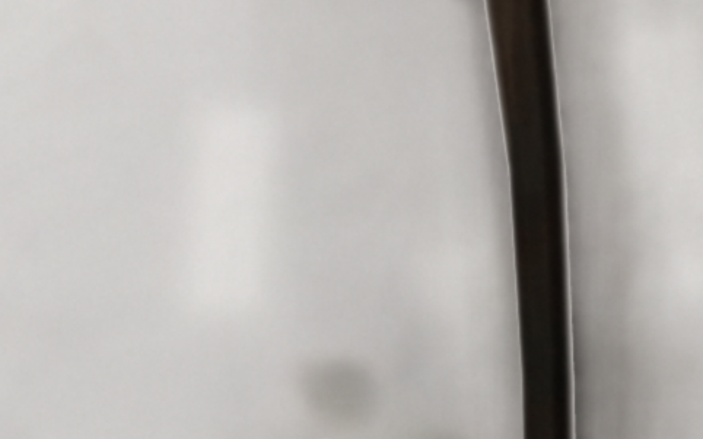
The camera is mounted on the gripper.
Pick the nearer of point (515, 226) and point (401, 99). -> point (515, 226)
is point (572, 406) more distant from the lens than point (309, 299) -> Nope
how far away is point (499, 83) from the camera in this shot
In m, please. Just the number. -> 0.134
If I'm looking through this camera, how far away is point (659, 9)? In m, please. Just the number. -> 0.153
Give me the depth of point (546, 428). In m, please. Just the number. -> 0.120
